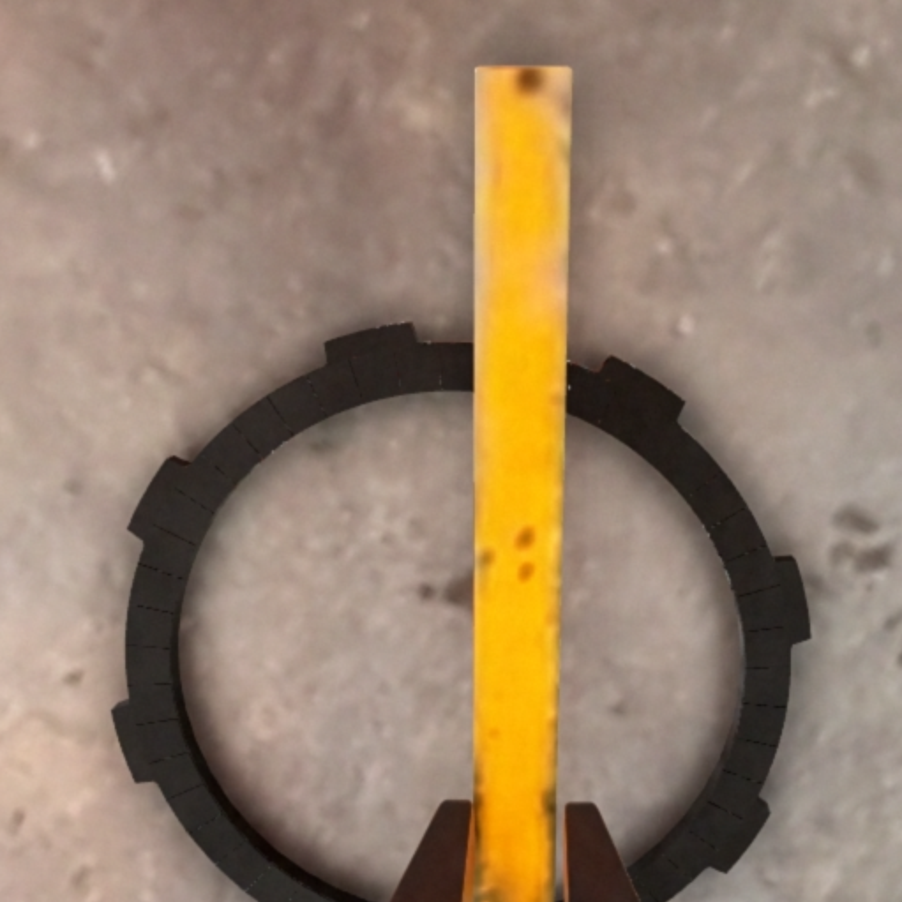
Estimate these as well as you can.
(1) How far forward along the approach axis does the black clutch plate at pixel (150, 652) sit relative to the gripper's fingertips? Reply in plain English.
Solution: Estimated 33 mm.
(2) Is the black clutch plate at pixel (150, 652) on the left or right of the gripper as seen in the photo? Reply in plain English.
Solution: I'd say left.
